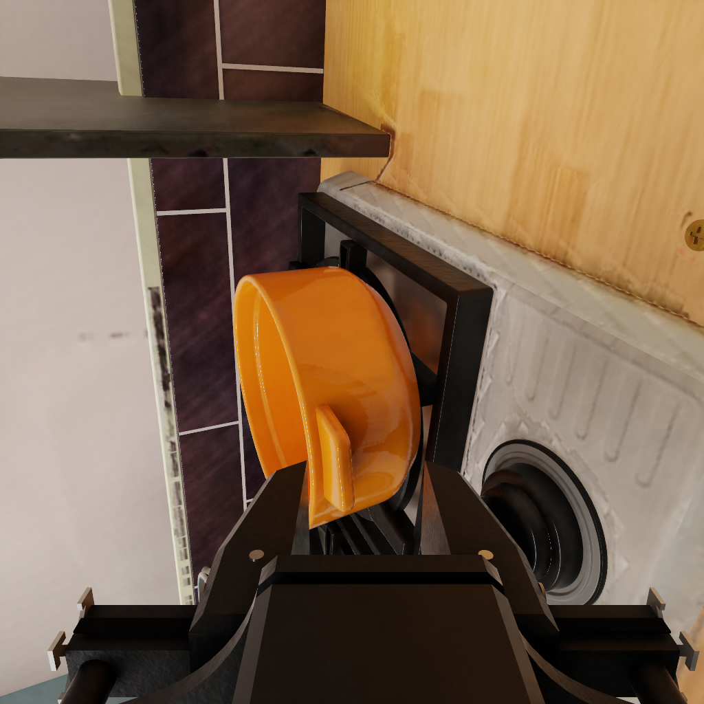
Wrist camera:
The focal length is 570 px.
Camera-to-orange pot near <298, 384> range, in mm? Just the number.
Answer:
160
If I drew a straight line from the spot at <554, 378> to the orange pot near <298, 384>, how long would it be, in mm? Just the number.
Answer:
70
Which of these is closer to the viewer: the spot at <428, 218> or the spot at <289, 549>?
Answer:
spot at <289, 549>
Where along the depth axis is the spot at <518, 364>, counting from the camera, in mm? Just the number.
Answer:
168
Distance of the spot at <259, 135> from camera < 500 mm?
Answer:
Yes
